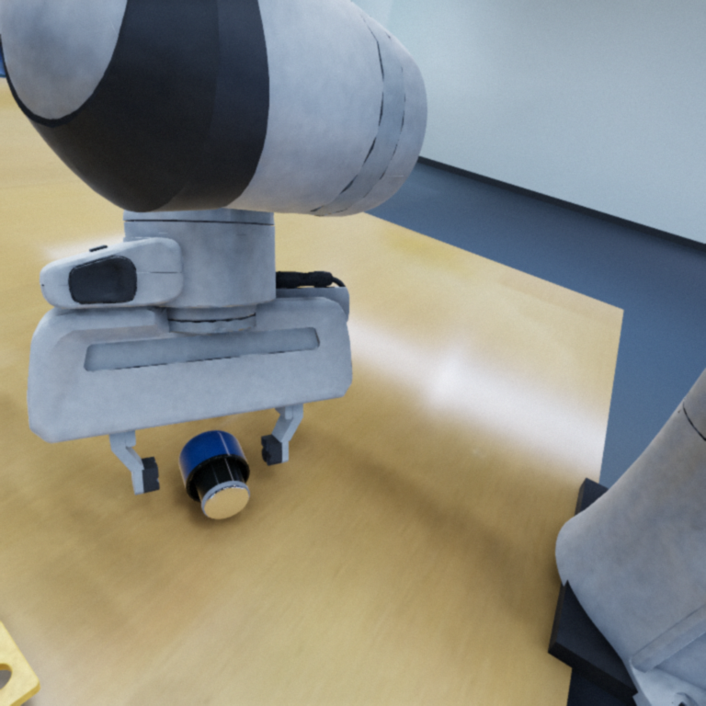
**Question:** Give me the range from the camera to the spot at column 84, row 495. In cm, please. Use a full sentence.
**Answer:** From where the picture was taken, the spot at column 84, row 495 is about 32.1 cm away.

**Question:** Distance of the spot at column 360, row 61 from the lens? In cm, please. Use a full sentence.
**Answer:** The depth of the spot at column 360, row 61 is 18.6 cm.

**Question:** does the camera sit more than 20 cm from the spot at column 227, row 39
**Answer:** No

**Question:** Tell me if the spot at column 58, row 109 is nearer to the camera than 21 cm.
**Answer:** Yes

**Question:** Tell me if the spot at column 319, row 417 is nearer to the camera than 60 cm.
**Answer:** Yes

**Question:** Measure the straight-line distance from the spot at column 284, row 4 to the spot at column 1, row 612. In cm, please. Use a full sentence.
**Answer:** The real-world distance between the spot at column 284, row 4 and the spot at column 1, row 612 is approximately 31.1 cm.

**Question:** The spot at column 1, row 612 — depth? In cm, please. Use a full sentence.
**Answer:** The depth of the spot at column 1, row 612 is 25.3 cm.

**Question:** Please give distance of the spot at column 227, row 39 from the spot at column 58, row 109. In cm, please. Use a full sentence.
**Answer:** Measured point to point, the spot at column 227, row 39 and the spot at column 58, row 109 are 5.4 cm apart.

